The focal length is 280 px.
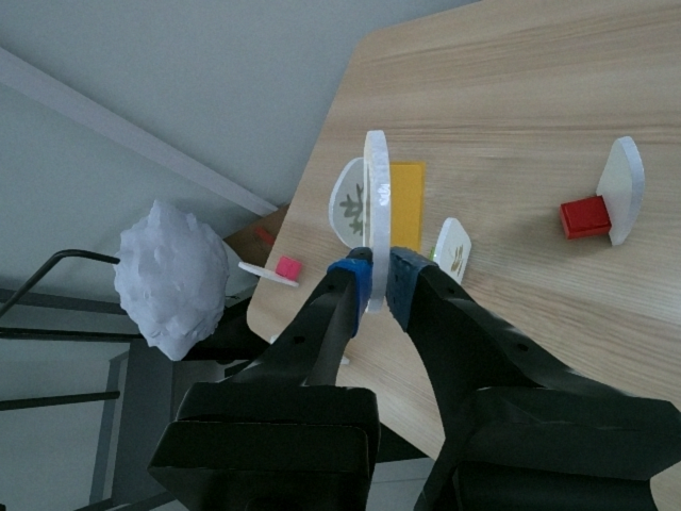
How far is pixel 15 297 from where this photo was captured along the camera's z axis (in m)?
0.773

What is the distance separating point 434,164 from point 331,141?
21.2cm

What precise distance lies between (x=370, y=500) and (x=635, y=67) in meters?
1.288

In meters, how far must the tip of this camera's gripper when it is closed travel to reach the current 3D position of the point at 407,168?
0.074

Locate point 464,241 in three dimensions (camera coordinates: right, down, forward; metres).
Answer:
(0.133, -0.015, 0.304)

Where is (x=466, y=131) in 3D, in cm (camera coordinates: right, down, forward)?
(16.8, -16.5, 37.8)

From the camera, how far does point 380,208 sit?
0.329 feet

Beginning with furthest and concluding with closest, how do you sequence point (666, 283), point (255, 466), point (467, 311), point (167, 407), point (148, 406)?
point (148, 406) → point (167, 407) → point (666, 283) → point (467, 311) → point (255, 466)

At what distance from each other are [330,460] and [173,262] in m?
0.873

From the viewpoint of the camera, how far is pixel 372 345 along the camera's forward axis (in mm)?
364

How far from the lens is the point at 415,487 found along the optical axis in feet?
3.078

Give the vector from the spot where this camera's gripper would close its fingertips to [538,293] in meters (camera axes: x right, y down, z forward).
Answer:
(0.184, 0.039, 0.162)

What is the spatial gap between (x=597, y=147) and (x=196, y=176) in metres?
0.829

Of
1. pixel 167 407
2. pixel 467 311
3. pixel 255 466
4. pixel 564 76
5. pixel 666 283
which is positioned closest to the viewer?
pixel 255 466

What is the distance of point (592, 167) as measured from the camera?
29.0cm

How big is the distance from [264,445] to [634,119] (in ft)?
1.382

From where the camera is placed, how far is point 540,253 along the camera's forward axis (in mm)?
294

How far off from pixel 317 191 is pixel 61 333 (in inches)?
47.52

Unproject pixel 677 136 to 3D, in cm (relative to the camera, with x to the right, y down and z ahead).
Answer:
(31.0, -10.9, 26.1)

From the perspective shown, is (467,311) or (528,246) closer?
(467,311)

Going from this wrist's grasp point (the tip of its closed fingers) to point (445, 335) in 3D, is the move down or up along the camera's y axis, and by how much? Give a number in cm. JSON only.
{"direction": "down", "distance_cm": 2.4}

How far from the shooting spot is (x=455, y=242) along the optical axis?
0.916 ft

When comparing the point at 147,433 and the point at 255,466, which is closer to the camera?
the point at 255,466

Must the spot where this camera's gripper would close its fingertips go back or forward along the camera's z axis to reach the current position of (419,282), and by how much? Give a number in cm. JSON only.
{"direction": "back", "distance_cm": 3.4}

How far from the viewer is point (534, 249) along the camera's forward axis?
0.297m

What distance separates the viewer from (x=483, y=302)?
1.014 feet

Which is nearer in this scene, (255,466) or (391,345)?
(255,466)
